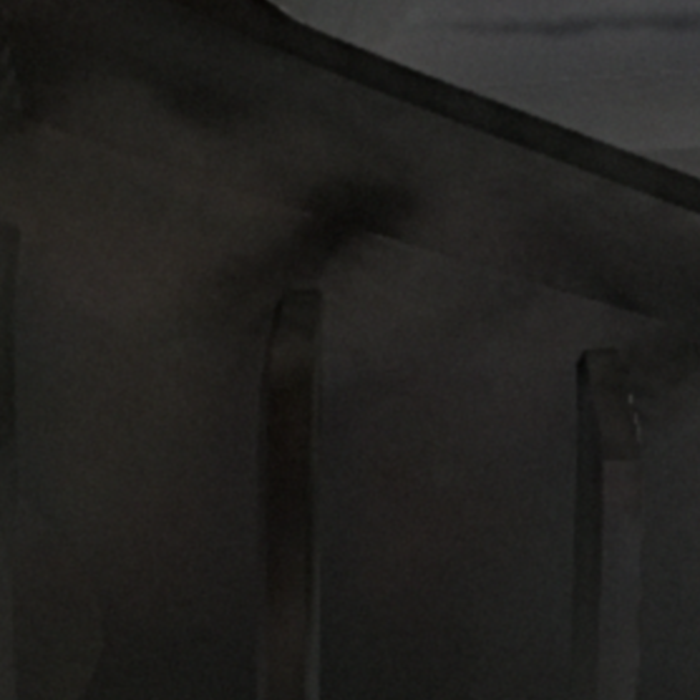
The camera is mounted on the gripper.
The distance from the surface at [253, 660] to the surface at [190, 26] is 5.3cm.
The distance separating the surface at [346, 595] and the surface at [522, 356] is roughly 2.1cm.
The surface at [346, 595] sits 9.5cm from the camera.
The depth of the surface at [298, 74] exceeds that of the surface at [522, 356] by 2.2cm.
